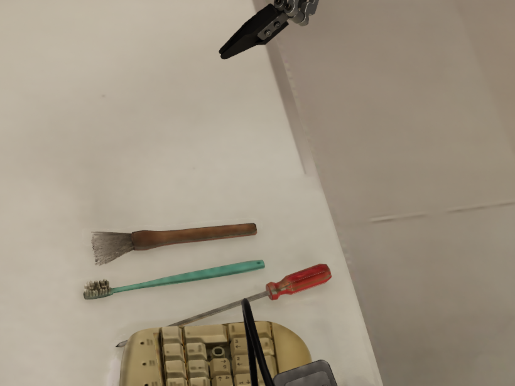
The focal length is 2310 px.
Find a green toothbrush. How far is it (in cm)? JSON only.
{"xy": [91, 289], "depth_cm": 203.6}
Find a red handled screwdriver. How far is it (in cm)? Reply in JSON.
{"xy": [294, 282], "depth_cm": 203.3}
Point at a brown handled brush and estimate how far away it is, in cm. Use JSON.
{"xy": [125, 241], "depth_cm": 207.9}
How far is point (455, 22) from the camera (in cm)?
307.6
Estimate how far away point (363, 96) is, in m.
2.98
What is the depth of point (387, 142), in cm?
292.0
